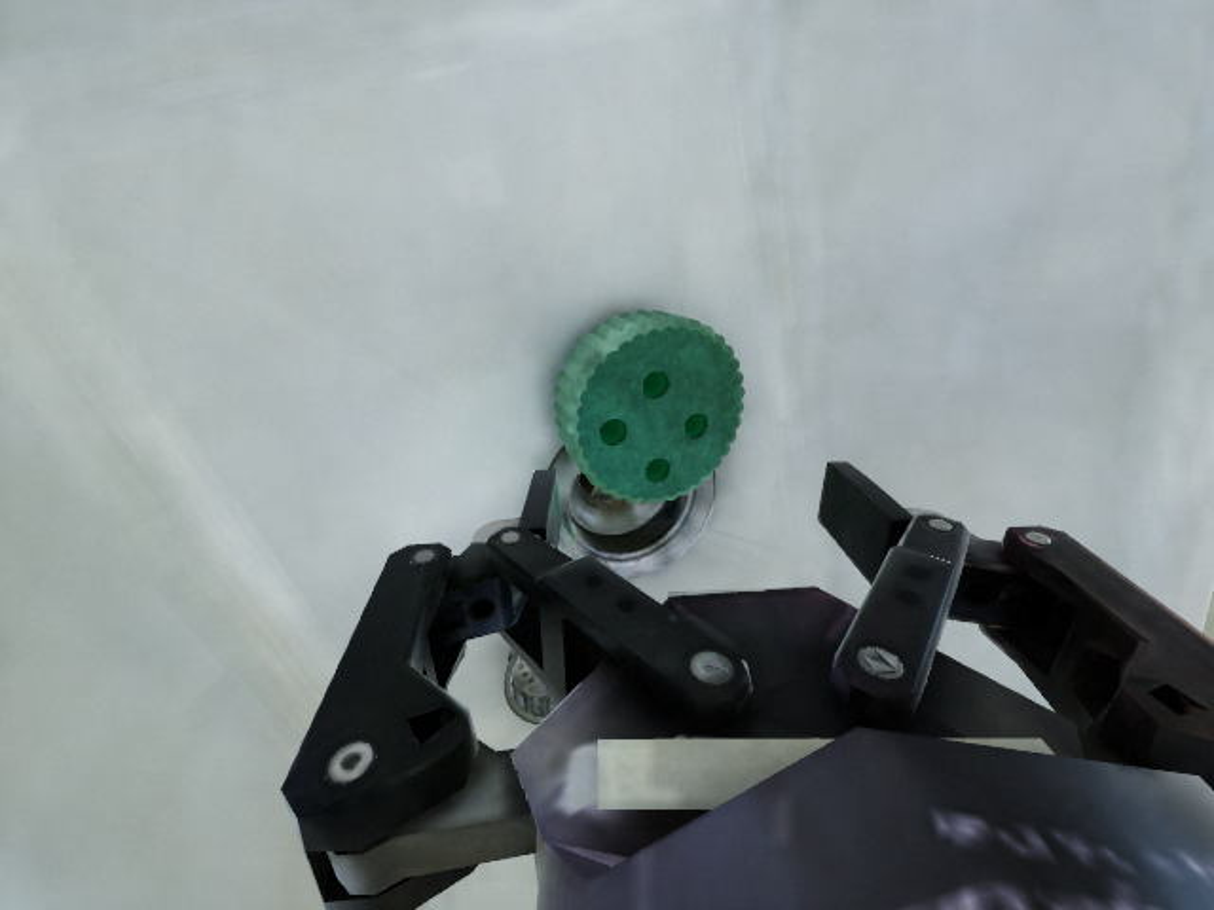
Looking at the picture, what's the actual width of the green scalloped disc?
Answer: 10 cm.
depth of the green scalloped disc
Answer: 25 cm.
